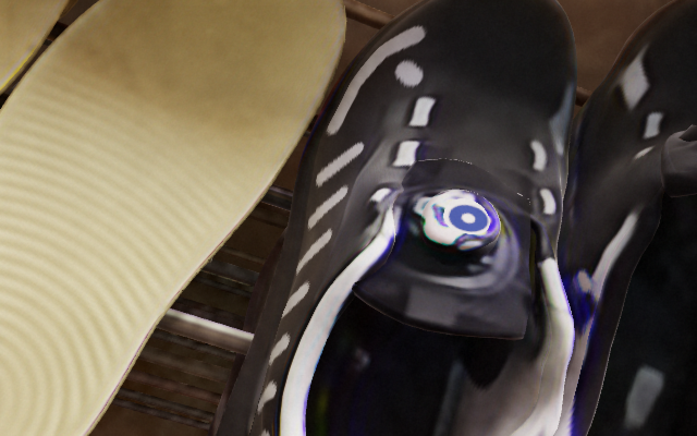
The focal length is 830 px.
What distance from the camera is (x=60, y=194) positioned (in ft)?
0.982

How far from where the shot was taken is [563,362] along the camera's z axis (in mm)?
252

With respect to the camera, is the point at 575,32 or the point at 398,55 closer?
the point at 398,55

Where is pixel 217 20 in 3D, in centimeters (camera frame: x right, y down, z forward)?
(-5.2, -7.8, 32.9)

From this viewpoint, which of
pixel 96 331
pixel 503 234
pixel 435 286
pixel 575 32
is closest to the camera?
pixel 435 286

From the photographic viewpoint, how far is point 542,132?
315 millimetres

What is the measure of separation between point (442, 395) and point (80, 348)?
0.426 ft

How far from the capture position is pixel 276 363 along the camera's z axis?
0.261 m

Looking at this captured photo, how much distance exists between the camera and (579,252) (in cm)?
28.6

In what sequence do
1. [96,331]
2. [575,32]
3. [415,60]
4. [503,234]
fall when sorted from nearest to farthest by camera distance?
[503,234] → [96,331] → [415,60] → [575,32]

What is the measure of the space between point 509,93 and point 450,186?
68mm

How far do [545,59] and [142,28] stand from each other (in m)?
0.158

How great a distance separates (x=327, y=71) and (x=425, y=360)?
0.392 ft

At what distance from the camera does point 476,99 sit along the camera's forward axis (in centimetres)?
30.9

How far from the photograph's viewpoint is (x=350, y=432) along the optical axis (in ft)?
0.972

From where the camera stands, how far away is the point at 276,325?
293 millimetres

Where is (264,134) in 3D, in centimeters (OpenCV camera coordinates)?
(-3.3, -3.2, 32.4)

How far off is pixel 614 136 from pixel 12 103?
0.229m

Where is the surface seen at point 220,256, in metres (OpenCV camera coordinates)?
(-0.159, 0.048, 1.038)

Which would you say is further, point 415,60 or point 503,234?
point 415,60

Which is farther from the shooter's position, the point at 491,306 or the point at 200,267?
the point at 200,267

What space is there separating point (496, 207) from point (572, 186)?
8.1cm

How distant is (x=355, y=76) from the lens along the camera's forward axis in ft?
1.070
